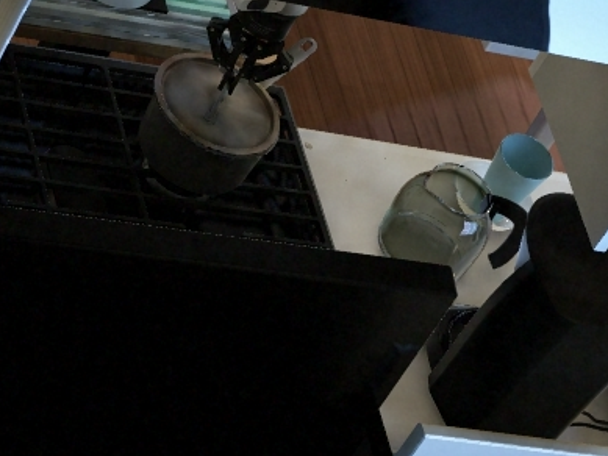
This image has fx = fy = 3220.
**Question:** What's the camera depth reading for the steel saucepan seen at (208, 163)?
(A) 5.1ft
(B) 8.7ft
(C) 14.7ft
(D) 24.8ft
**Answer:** C

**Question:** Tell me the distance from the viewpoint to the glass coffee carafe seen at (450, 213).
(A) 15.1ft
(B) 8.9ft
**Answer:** A

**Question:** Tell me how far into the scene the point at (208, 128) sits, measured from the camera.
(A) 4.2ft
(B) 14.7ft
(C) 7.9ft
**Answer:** B

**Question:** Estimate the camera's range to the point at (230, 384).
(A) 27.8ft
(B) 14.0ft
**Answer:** B

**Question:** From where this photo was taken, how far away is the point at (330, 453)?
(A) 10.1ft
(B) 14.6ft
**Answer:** B

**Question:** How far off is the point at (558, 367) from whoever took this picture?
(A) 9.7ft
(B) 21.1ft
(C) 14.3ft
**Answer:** C

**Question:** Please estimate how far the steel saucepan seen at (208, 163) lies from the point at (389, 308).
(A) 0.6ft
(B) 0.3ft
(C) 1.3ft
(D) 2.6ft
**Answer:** C

